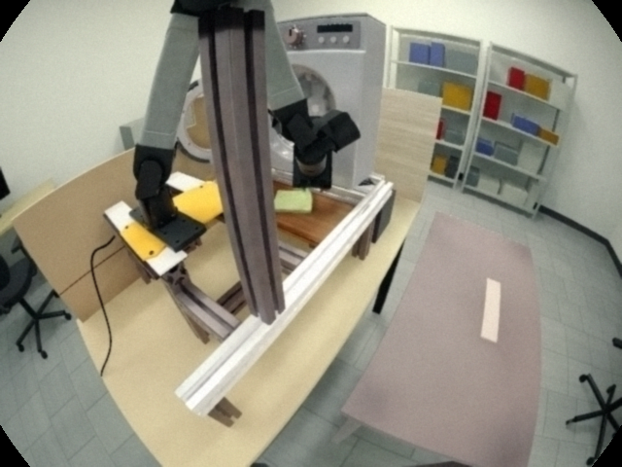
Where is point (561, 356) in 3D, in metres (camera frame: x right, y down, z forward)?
(1.664, 0.818, 0.924)

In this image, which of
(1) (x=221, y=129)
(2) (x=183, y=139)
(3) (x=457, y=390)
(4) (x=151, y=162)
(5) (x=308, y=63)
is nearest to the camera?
(1) (x=221, y=129)

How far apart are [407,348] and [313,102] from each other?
2.247 feet

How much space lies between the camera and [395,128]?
2.716 feet

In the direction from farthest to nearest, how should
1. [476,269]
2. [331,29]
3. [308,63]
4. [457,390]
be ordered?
1. [476,269]
2. [308,63]
3. [331,29]
4. [457,390]

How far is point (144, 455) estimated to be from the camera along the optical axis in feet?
2.114

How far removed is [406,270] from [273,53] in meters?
1.611

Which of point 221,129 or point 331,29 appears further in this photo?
point 331,29

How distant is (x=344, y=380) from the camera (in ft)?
3.474

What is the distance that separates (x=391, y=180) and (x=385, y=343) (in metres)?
0.669

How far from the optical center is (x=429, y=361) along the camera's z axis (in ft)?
1.410

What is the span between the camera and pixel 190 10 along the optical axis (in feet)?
0.658

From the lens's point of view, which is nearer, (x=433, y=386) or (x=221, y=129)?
(x=221, y=129)

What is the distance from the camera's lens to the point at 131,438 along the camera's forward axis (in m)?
0.696

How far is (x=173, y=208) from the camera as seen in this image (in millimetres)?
390

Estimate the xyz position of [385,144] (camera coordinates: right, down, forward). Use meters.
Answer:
(0.281, -0.336, 0.883)

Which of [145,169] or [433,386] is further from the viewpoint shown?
[433,386]

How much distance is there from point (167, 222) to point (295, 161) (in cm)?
28.8

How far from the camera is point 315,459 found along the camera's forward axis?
0.751m

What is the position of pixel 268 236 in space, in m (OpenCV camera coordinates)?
(-0.044, 0.004, 0.257)

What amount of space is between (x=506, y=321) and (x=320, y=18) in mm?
869

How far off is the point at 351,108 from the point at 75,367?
1937 millimetres

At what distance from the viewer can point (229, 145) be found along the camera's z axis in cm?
18.2
